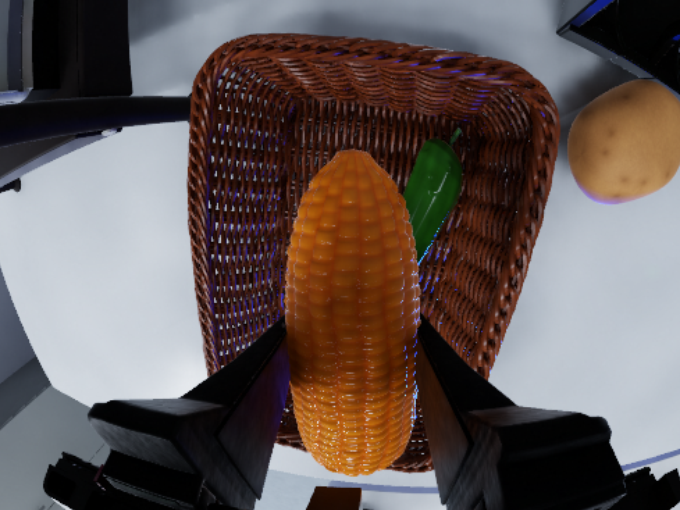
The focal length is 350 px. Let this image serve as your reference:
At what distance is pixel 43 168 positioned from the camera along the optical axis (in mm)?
314

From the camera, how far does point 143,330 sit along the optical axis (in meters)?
0.351

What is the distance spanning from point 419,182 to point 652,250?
0.663 ft

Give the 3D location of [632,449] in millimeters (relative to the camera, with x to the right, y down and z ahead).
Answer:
(337, 245, 271)

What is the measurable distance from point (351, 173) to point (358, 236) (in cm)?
1.9

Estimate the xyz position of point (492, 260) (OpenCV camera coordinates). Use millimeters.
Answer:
(84, 4, 181)

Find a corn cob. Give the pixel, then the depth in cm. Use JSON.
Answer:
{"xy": [337, 370], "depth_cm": 11.0}

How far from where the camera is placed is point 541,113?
133mm

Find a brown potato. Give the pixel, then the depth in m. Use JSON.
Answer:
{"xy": [637, 145], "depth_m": 0.127}

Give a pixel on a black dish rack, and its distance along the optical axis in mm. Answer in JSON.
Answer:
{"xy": [611, 9], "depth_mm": 121}

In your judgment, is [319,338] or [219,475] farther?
[319,338]

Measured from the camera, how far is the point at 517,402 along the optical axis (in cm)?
27.4

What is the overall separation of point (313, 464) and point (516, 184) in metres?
0.376

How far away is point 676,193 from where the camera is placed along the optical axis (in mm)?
175

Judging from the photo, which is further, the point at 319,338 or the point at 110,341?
the point at 110,341

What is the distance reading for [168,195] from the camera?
276 mm

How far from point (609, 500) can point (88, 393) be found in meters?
0.681

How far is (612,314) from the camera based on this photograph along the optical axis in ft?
0.732

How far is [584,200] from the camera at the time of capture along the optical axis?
0.655 feet

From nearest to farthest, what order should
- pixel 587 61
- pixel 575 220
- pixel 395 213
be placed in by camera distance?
pixel 395 213, pixel 587 61, pixel 575 220
